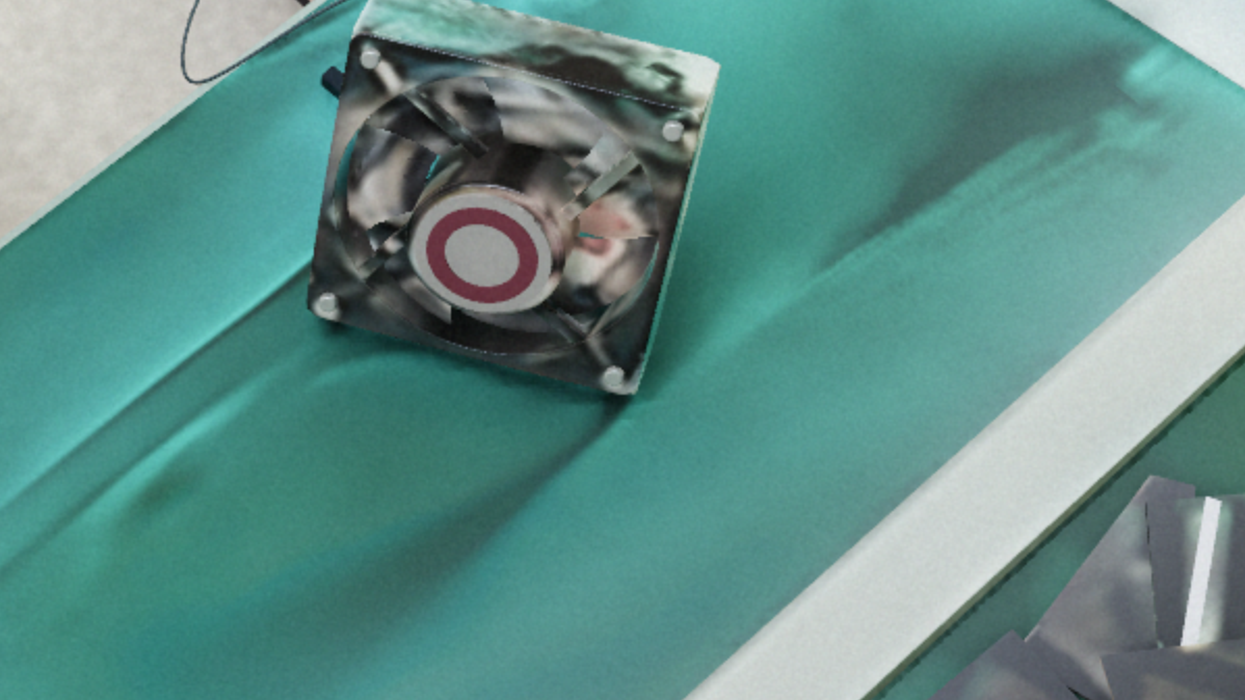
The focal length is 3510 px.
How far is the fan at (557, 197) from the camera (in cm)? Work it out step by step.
True size ~ 12.6 cm
Edge pixels: (330, 141), (681, 229)
Size in pixels = sqrt((681 - 330)**2 + (229 - 141)**2) = 362 px
Depth = focal length * true size / size in pixels = 3510 * 12.6 / 362 = 122.2 cm
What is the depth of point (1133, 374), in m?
1.27
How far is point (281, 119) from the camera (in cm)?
133.1
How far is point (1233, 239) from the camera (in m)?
1.30
